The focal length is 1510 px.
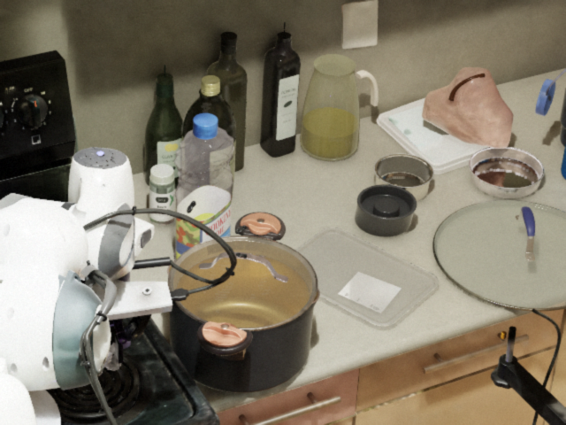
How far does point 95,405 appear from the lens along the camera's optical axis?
88.19 inches

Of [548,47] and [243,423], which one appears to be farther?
[548,47]

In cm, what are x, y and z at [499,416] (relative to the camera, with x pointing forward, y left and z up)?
(269.5, -38.6, -36.4)

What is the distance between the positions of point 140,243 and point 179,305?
0.211 m

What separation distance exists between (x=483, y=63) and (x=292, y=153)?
0.464 meters

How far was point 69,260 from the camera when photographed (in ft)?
5.285

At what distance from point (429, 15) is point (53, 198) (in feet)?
2.702

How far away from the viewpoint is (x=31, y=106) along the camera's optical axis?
94.39 inches

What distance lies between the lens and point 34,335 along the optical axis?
1.490 metres

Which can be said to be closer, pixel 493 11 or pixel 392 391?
pixel 392 391

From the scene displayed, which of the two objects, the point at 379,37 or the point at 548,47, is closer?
the point at 379,37

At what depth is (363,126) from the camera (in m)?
2.921

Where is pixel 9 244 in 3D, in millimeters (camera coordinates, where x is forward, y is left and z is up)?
(1556, 282, -33)

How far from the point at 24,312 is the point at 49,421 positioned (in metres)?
0.686

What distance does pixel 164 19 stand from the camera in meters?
2.599

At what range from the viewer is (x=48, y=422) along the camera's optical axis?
2146mm

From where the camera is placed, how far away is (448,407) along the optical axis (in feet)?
8.564
